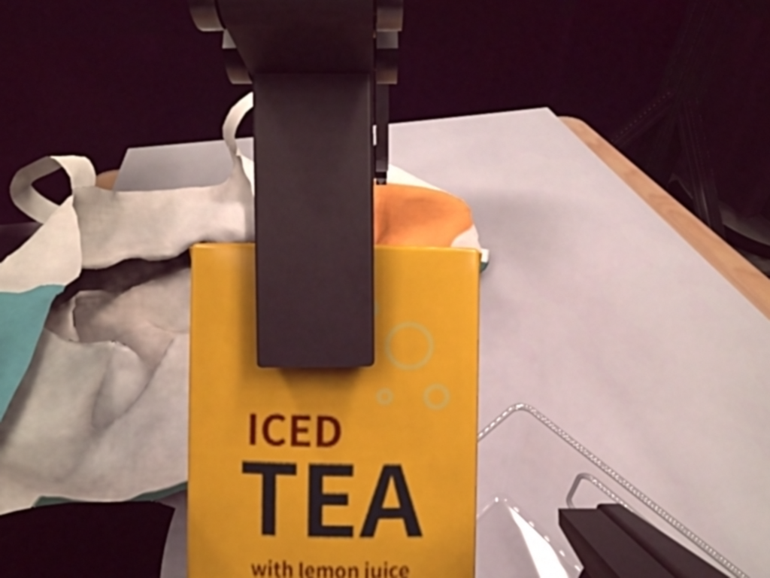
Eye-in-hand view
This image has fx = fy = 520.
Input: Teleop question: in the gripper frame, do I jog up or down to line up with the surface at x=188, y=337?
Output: Up.
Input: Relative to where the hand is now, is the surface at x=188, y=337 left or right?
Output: Left.
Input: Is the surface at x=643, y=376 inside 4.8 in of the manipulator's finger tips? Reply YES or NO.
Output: NO.
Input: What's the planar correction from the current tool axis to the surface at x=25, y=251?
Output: 222 mm left and 87 mm up.
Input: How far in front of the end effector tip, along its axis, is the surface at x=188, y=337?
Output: 208 mm.
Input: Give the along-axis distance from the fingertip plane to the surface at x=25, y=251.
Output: 219 mm.
